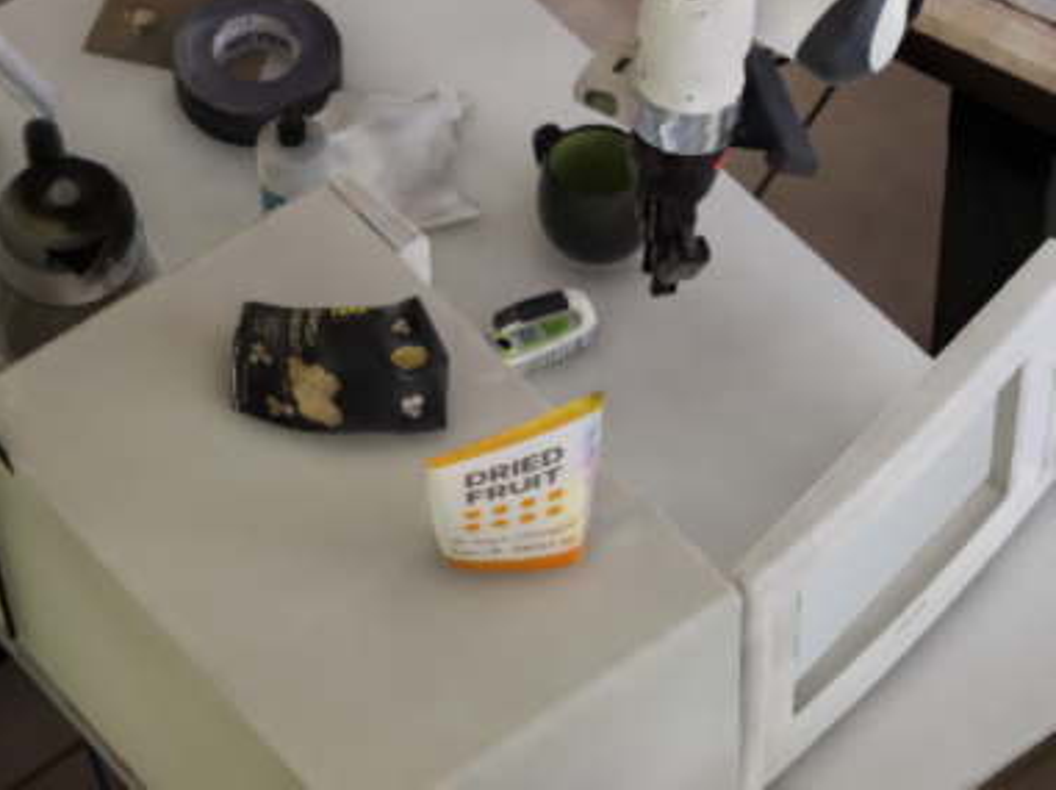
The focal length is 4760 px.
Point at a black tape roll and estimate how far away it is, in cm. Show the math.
Position in the image: (203, 59)
Opposite edges: (177, 100), (332, 19)
Size in the image = sqrt((332 - 177)^2 + (100 - 19)^2) = 175 px
Actual size ≈ 15.9 cm
Depth = focal length * actual size / size in the image = 4760 * 15.9 / 175 = 432.5 cm
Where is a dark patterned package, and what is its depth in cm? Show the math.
Position in the image: (372, 395)
Opposite edges: (233, 365), (449, 365)
Size in the image = 449 - 233 = 216 px
Actual size ≈ 16.9 cm
Depth = focal length * actual size / size in the image = 4760 * 16.9 / 216 = 372.4 cm
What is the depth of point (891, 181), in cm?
522.7
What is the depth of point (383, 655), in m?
3.568
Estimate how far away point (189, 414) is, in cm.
372.2
